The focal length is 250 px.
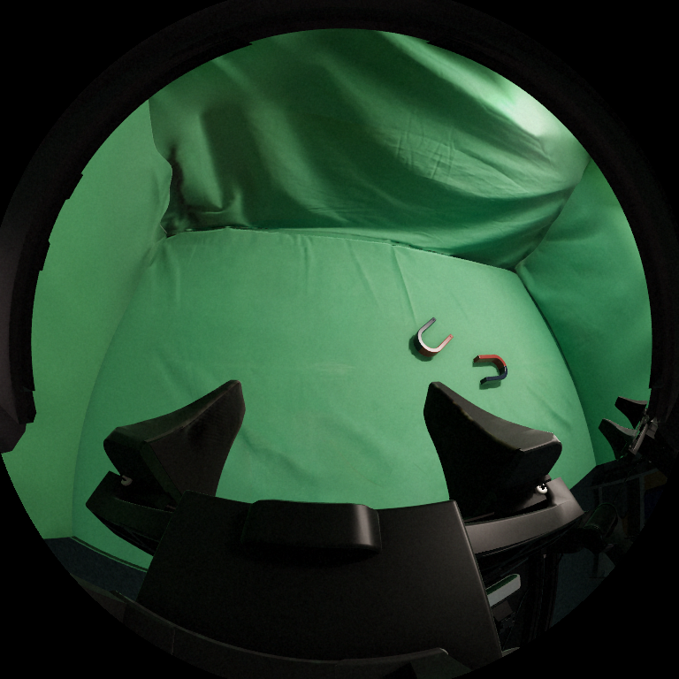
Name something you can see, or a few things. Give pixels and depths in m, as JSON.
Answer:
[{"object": "magnet", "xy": [416, 339], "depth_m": 0.446}]

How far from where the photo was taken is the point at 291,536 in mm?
24

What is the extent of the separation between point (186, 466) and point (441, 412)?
0.105 metres

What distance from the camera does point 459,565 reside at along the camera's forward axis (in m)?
0.021

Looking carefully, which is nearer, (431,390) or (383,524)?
(383,524)

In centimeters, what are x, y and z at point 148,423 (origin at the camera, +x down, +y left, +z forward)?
(3.0, 6.7, 6.5)

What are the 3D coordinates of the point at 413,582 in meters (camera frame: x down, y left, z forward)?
(0.032, -0.010, 0.020)

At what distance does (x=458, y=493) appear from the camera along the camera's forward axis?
74mm

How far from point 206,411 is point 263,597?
0.265 ft

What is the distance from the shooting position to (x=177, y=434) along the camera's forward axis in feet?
0.213

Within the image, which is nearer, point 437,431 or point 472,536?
point 472,536

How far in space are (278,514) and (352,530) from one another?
1.0 centimetres

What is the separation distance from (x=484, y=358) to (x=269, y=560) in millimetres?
528

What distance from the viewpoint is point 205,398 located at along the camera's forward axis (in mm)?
94

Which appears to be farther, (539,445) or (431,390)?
(431,390)

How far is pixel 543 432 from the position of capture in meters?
0.055

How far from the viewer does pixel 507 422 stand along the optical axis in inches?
2.75

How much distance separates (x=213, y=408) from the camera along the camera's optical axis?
9.1cm
